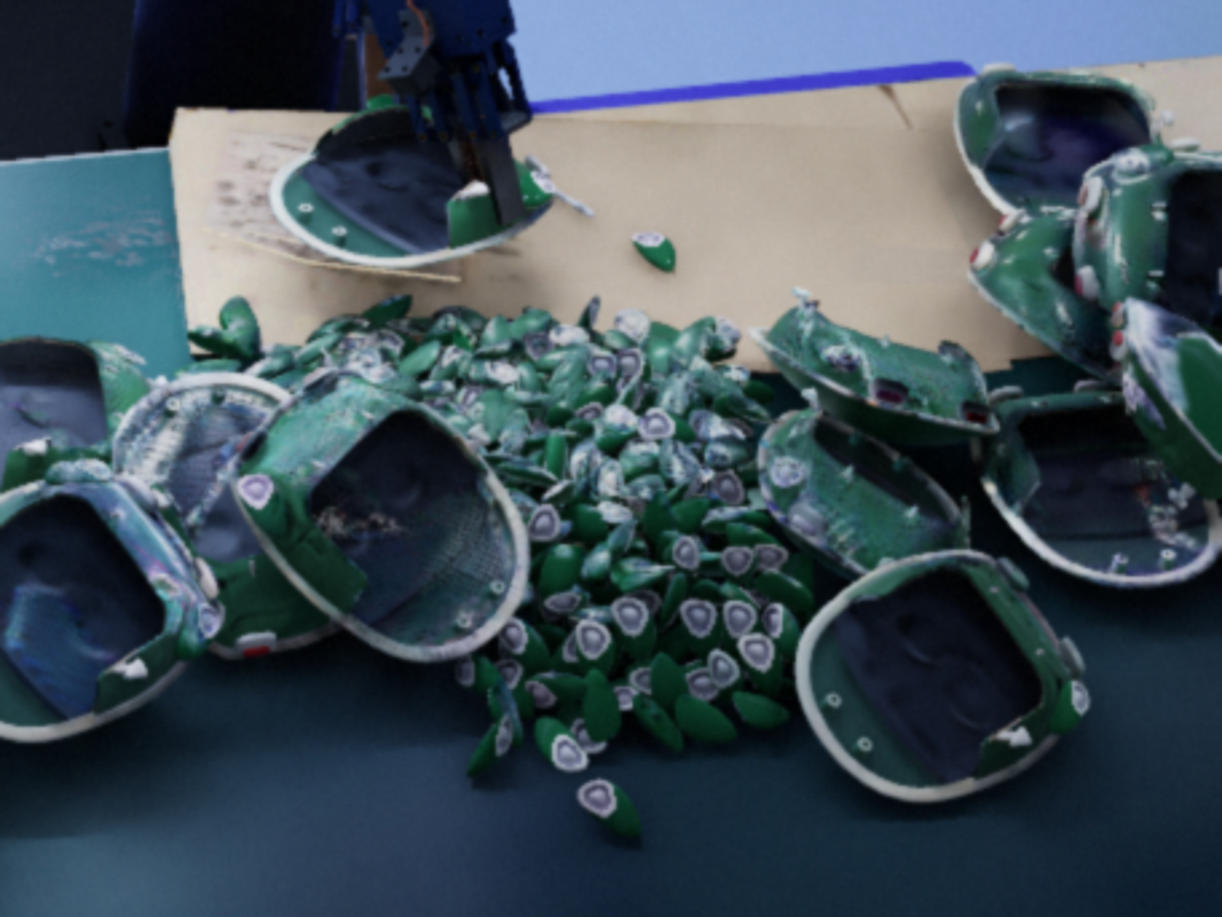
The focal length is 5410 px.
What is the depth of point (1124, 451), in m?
3.342
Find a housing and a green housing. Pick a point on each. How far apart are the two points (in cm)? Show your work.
Housing: pixel (979, 655), depth ≈ 315.4 cm
Green housing: pixel (424, 221), depth ≈ 334.9 cm
Difference in the image plane ≈ 41.0 cm
Depth difference = 334.9 − 315.4 = 19.5 cm
Straight-line distance = √(difference in the image plane² + depth difference²) = √(41.0² + 19.5²) = 45.4 cm
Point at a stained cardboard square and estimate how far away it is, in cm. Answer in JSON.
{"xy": [221, 215], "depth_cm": 345.2}
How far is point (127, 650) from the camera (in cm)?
302.9
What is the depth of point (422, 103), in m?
3.416
